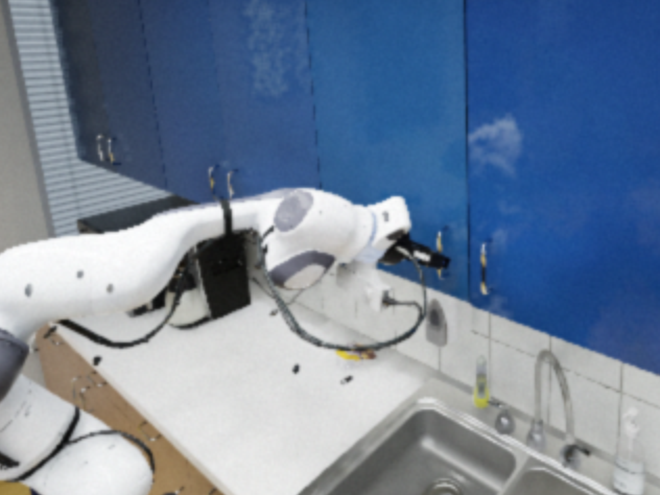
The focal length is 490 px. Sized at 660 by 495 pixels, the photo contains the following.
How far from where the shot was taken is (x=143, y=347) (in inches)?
87.08

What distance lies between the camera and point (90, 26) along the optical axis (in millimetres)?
2097

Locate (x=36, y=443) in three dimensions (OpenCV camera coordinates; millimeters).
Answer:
(-365, 243, 947)

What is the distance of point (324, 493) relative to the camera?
56.82 inches

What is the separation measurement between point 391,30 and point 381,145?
0.25m

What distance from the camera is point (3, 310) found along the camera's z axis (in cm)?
78.8

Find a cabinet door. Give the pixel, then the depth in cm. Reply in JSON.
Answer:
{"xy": [635, 21], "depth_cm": 54.7}

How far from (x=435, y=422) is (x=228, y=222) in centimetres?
104.0

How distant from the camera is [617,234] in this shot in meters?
0.69

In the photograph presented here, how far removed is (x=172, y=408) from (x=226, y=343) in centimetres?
31.9

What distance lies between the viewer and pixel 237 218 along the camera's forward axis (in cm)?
90.1

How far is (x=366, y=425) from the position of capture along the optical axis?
1606 mm

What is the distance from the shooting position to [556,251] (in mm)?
795

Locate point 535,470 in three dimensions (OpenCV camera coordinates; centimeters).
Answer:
(56.9, 56.3, 133.3)
